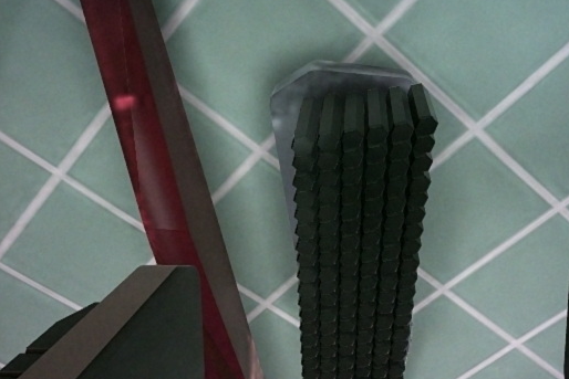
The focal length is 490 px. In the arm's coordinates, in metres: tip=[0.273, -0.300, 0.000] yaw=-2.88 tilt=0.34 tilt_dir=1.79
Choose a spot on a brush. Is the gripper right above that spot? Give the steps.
Brush: pixel (327, 159)
Going straight down, the gripper lands at: (376, 168)
Error right in the image ≈ -0.011 m
Error up in the image ≈ 0.003 m
Image right, in the arm's axes = (cos(yaw), sin(yaw)) = (cos(-2.88), sin(-2.88)) = (-0.966, -0.259)
Image up, in the arm's axes = (-sin(yaw), cos(yaw)) = (0.259, -0.966)
Move = error right × image right + error up × image up = -0.011 × (-0.966, -0.259) + 0.003 × (0.259, -0.966) = (0.011, 0.000) m
New position = tip + move = (0.273, -0.300) + (0.011, 0.000) = (0.284, -0.300) m
Distance to move = √(0.011² + 0.000²) = 0.011 m
Lined up (within 0.02 m)? 0.011 < 0.02, so yes
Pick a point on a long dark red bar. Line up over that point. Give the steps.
Long dark red bar: pixel (169, 225)
Going straight down, the gripper lands at: (376, 168)
Error right in the image ≈ -0.053 m
Error up in the image ≈ -0.024 m
Image right, in the arm's axes = (cos(yaw), sin(yaw)) = (cos(-2.88), sin(-2.88)) = (-0.966, -0.259)
Image up, in the arm's axes = (-sin(yaw), cos(yaw)) = (0.259, -0.966)
Move = error right × image right + error up × image up = -0.053 × (-0.966, -0.259) + (-0.024) × (0.259, -0.966) = (0.045, 0.037) m
New position = tip + move = (0.273, -0.300) + (0.045, 0.037) = (0.318, -0.263) m
Distance to move = √(0.045² + 0.037²) = 0.058 m
Lined up already (within 0.02 m)? 0.058 ≥ 0.02, so no
